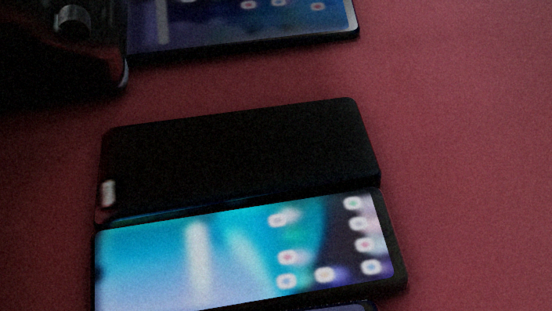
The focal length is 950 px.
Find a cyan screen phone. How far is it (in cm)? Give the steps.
Pixel: (280, 237)
Edges: (89, 286), (397, 237)
Apparent size = √((397 - 89)² + (286 - 237)²) = 312 px
True size ≈ 16.5 cm
Depth = focal length × true size / apparent size = 950 × 16.5 / 312 = 50.2 cm
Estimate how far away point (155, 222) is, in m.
0.529
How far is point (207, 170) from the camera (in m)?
0.552
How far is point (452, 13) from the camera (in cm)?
66.5
